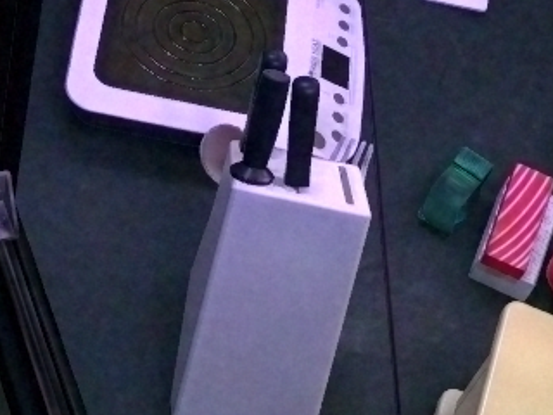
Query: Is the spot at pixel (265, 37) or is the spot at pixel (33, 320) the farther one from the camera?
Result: I think the spot at pixel (265, 37).
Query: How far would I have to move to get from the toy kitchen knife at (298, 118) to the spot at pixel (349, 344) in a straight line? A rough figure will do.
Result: Looks like 18 cm.
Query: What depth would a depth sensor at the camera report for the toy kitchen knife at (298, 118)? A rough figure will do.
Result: The camera is 70 cm from the toy kitchen knife at (298, 118).
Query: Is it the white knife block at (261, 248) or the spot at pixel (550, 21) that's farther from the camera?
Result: The spot at pixel (550, 21) lies farther out.
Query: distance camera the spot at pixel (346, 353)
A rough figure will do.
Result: I'd estimate 83 cm.
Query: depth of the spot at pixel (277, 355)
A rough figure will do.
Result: Maybe 74 cm.
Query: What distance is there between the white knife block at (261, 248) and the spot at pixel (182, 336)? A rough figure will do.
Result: The distance is about 10 cm.
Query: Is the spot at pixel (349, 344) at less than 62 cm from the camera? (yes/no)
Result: No.
